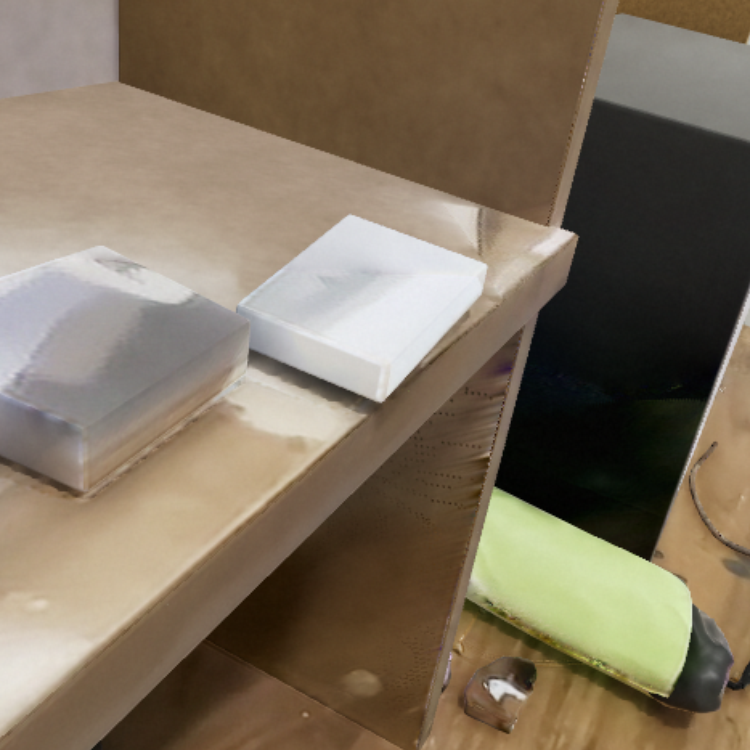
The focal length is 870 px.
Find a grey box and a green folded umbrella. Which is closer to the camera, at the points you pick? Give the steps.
Grey box: at (79, 360), depth ≈ 12.2 cm
Green folded umbrella: at (570, 609), depth ≈ 39.6 cm
Comparison: 12.2 < 39.6
Closer to the camera: grey box
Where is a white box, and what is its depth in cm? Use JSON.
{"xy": [338, 336], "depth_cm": 14.2}
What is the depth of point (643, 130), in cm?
38.3
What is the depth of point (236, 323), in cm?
13.9
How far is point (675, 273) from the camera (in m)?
0.401
